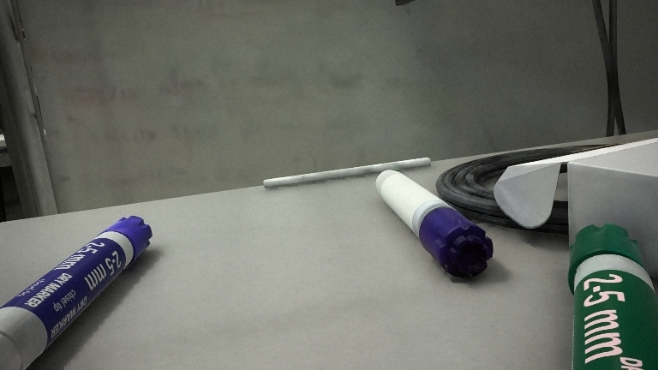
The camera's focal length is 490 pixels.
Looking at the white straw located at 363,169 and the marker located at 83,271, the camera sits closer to the marker.
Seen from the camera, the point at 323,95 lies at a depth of 91.8 centimetres.
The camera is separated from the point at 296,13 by 88.5 centimetres.
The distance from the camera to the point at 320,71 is 91.0 centimetres.
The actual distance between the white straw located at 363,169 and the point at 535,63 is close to 75.1 centimetres.
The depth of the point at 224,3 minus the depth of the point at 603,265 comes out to 74.7 centimetres.
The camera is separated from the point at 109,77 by 86.1 centimetres.
